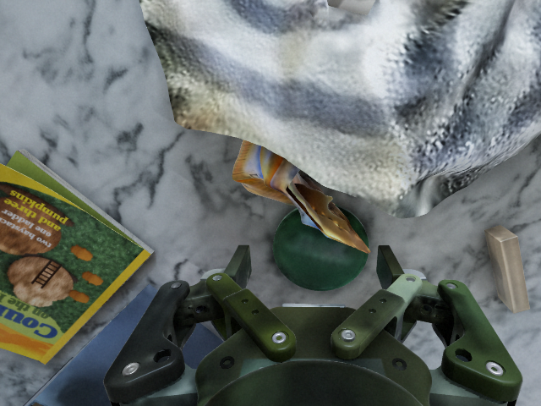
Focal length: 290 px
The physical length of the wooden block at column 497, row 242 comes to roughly 8 cm.
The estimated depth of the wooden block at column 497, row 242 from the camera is 24 cm.
